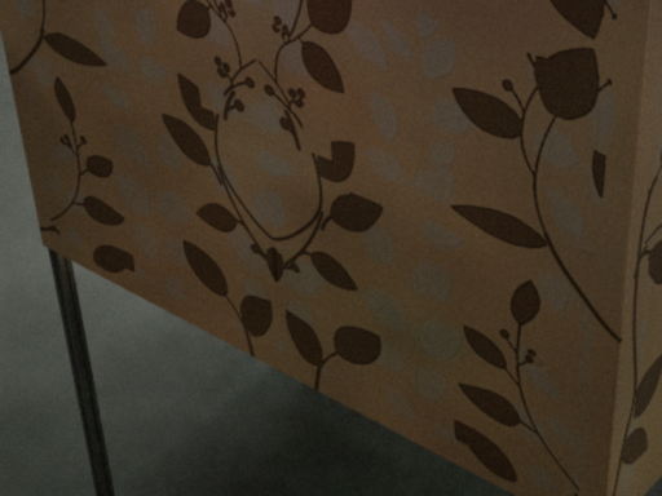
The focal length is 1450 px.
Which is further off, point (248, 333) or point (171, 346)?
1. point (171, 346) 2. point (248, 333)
1

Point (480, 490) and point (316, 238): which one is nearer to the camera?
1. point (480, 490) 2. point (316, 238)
2

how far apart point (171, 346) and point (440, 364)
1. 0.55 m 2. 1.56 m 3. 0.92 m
2

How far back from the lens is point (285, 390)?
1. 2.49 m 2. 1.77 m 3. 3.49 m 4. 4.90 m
3

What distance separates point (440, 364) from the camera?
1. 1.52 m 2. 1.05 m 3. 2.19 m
3

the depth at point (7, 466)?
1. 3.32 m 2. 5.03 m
1

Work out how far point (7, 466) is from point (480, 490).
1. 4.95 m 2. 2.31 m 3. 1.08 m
3

